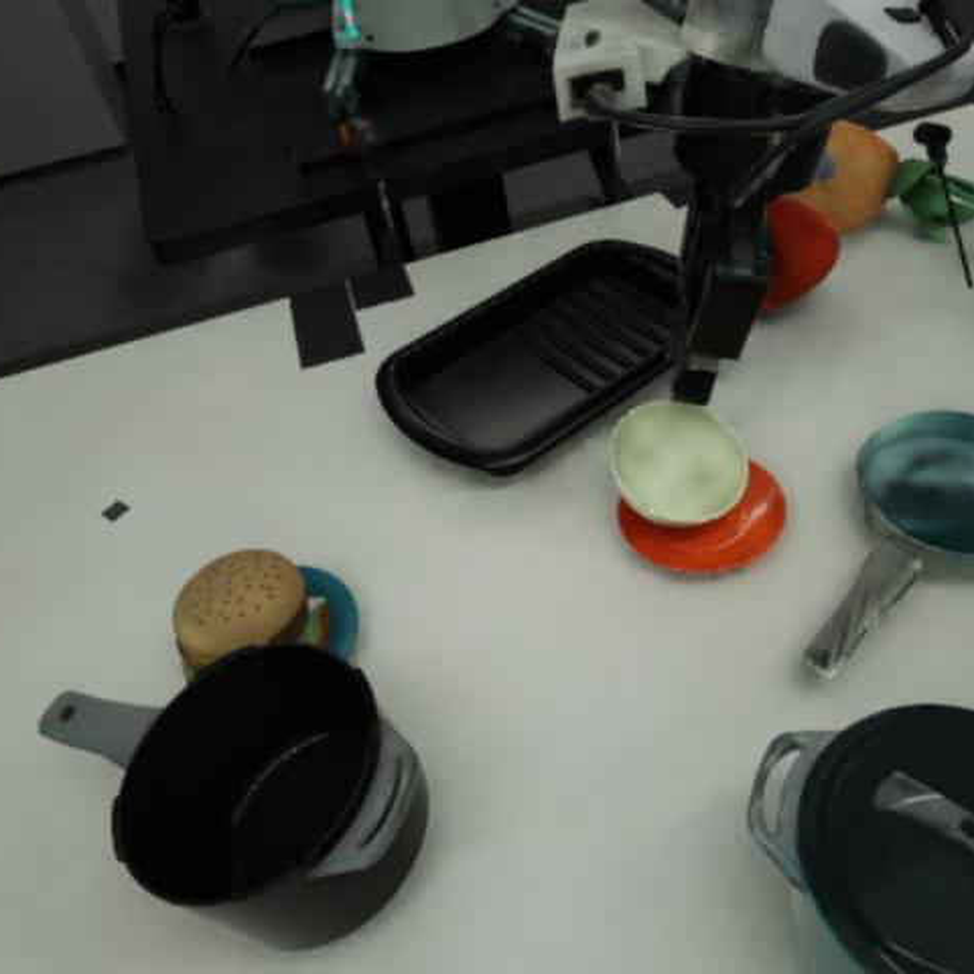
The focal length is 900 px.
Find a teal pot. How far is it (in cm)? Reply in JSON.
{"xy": [835, 956], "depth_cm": 31.8}
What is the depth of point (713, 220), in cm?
45.9
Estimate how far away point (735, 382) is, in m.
0.627
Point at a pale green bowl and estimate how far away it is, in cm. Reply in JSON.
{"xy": [688, 445], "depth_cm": 55.7}
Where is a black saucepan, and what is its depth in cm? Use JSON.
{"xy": [240, 782], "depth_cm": 44.6}
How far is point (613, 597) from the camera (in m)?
0.515
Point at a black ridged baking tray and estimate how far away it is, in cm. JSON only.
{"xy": [577, 331], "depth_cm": 68.0}
